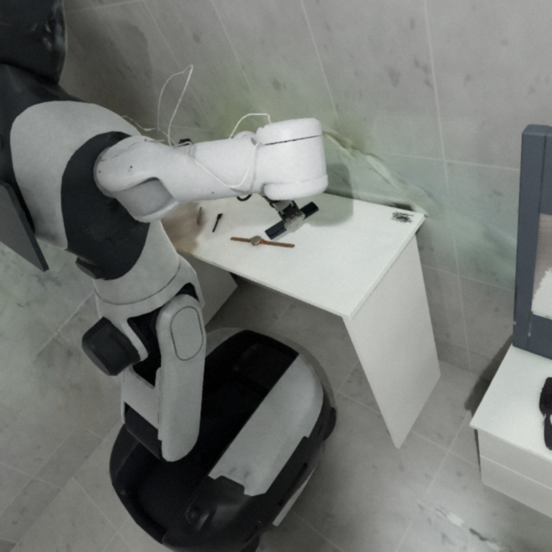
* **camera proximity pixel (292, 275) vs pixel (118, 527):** pixel (292, 275)
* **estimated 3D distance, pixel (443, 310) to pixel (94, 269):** 1.03 meters
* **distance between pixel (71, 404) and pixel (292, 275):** 1.27 meters
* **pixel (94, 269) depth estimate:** 1.03 meters
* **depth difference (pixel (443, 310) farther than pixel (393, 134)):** 0.44 meters
